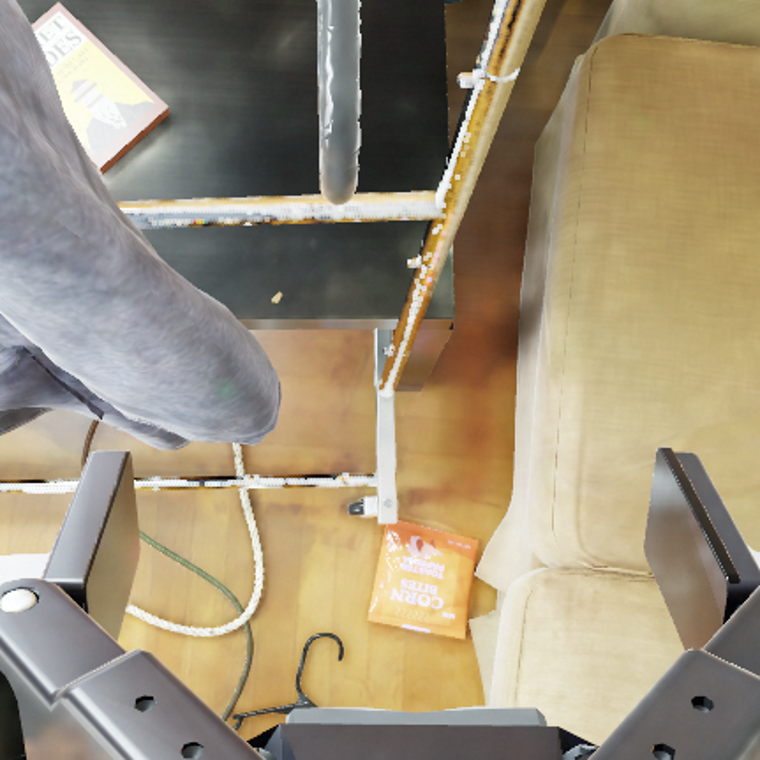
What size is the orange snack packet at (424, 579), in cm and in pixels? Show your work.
Actual size ≈ 14.3 cm
Edges: (415, 629), (435, 529)
Size in the image = √((435 - 415)² + (629 - 529)²) = 102 px
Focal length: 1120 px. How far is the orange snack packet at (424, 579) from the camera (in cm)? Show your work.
Depth = focal length · actual size / size in the image = 1120 · 14.3 / 102 = 157.0 cm
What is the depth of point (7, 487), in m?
1.53
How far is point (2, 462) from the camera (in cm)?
163.9
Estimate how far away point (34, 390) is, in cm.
68.0
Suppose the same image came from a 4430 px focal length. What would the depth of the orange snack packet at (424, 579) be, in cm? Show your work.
Depth = focal length · actual size / size in the image = 4430 · 14.3 / 102 = 621.1 cm
